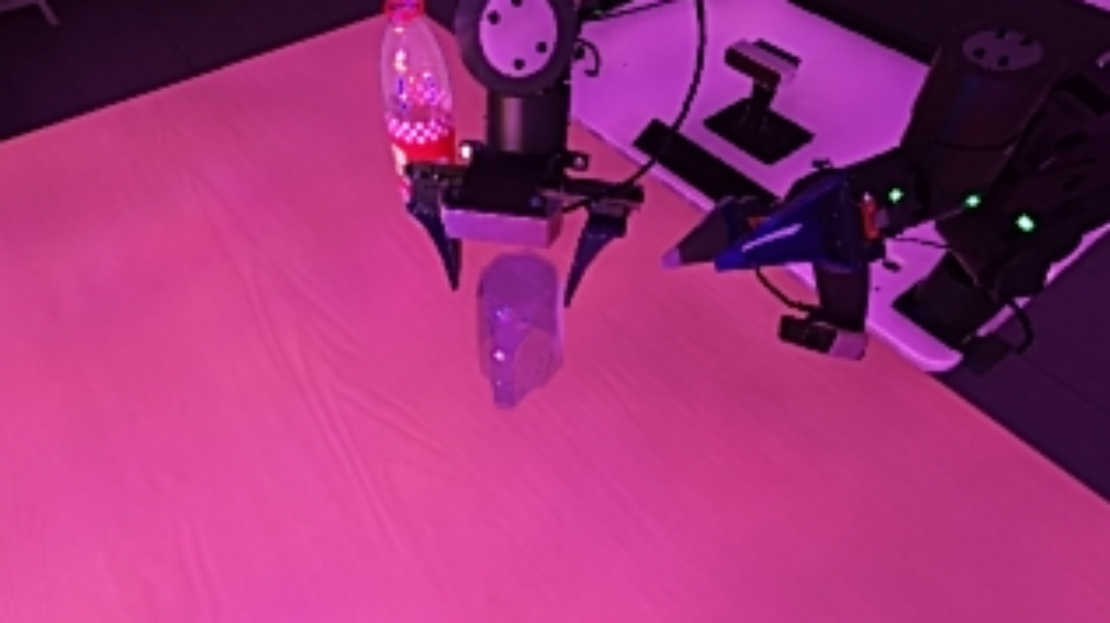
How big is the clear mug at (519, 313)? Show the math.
Actual size ≈ 12.6 cm
Endpoints: (519, 252), (519, 401)
Size in pixels = 401 - 252 = 149 px
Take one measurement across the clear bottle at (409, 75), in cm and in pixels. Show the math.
Actual size ≈ 5.8 cm
Endpoints: (380, 80), (447, 69)
Size in pixels = sqrt((447 - 380)^2 + (80 - 69)^2) = 68 px
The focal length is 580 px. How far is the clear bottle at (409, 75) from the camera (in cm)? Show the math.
Distance = focal length * actual size / size in pixels = 580 * 5.8 / 68 = 49.5 cm
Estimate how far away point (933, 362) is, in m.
0.530
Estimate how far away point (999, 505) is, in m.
0.454
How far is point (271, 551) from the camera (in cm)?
43.8
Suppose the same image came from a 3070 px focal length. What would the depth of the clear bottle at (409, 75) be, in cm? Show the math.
Distance = focal length * actual size / size in pixels = 3070 * 5.8 / 68 = 261.9 cm
